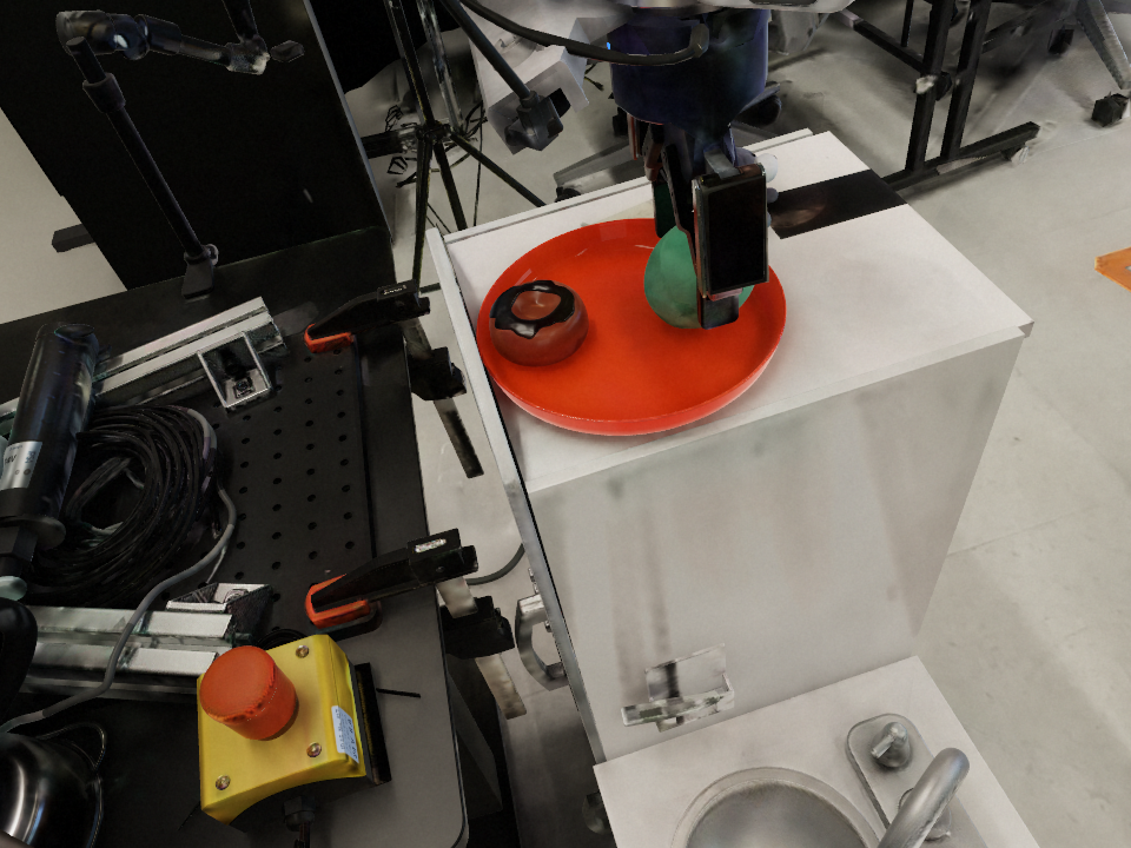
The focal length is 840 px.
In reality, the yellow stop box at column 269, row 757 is 9.8 cm wide.
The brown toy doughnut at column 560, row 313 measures 5.9 cm across.
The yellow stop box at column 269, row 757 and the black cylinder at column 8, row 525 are 26.0 cm apart.
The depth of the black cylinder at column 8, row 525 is 54.1 cm.
